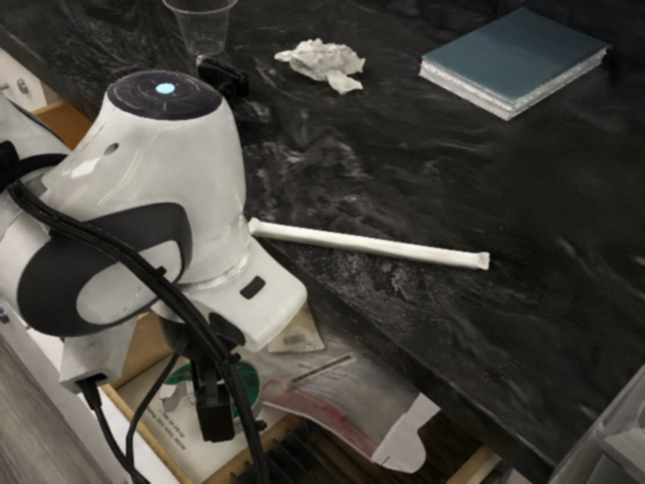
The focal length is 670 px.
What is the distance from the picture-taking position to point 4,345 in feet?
5.311

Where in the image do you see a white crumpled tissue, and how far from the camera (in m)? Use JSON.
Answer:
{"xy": [319, 57], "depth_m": 0.854}

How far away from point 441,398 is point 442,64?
0.481 metres

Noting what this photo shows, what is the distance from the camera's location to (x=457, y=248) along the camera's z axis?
0.660 metres

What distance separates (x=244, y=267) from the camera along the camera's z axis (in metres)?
0.495

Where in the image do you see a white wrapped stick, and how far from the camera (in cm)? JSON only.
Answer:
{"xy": [280, 230], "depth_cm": 65.5}

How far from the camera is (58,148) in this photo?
43.1cm

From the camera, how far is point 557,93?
0.881 metres

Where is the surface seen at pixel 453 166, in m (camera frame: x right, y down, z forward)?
(0.148, -0.085, 0.757)

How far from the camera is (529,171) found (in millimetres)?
754

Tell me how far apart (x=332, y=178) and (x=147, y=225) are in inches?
14.40

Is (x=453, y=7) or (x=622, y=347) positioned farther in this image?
(x=453, y=7)

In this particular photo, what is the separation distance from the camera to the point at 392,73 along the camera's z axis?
0.906 m

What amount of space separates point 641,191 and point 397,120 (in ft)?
0.947

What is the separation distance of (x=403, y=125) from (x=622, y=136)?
0.872 ft

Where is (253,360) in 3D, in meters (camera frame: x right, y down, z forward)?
(-0.076, 0.131, 0.737)

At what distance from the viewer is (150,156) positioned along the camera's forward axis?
15.34 inches

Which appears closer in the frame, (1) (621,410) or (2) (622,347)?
(2) (622,347)

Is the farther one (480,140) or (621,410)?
(480,140)
